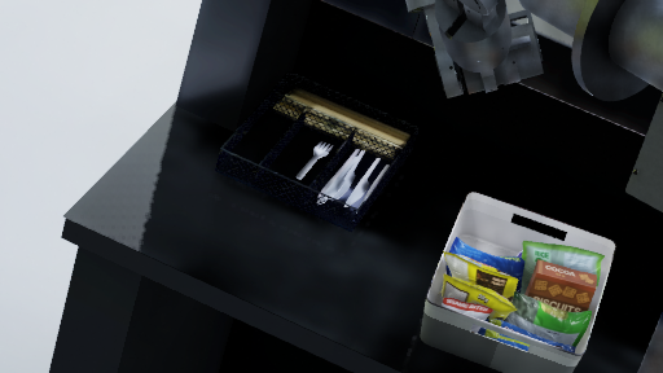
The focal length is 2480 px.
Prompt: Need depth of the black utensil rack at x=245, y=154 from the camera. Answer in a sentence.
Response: The black utensil rack at x=245, y=154 sits 13.5ft from the camera.

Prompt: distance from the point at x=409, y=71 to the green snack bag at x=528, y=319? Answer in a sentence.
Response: The actual distance between the point at x=409, y=71 and the green snack bag at x=528, y=319 is close to 2.1ft.

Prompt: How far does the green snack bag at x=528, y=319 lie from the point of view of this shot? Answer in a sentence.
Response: The range from the camera to the green snack bag at x=528, y=319 is 12.5ft.

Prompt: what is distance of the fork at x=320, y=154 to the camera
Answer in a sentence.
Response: In camera coordinates, the fork at x=320, y=154 has a depth of 13.7ft.

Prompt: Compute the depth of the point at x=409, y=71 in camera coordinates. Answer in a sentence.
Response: By my estimate, the point at x=409, y=71 is 14.1ft from the camera.

